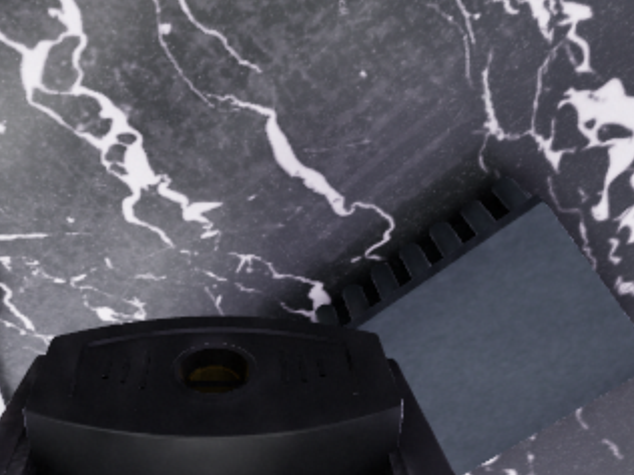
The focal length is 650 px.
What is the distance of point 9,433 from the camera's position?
0.320 ft

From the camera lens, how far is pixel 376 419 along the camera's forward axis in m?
0.098

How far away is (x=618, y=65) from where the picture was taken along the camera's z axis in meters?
0.227

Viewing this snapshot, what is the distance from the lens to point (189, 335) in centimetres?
11.1

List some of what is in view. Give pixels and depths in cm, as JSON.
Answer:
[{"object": "black box", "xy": [512, 277], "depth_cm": 23.8}]

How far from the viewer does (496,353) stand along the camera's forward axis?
25.9cm

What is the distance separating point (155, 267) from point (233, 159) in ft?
0.169

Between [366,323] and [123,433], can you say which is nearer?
[123,433]

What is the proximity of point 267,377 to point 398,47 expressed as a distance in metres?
0.136

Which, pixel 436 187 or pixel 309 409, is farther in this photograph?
pixel 436 187

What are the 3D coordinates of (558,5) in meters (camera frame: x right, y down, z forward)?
(0.074, -0.072, 0.210)

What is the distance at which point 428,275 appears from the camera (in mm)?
232

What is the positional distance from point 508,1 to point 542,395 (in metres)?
0.156

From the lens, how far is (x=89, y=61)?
7.36 inches

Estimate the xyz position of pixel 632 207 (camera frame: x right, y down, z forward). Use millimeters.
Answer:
(117, -12, 263)

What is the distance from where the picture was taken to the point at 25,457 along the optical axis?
0.307 ft

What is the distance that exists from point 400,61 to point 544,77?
0.050 metres
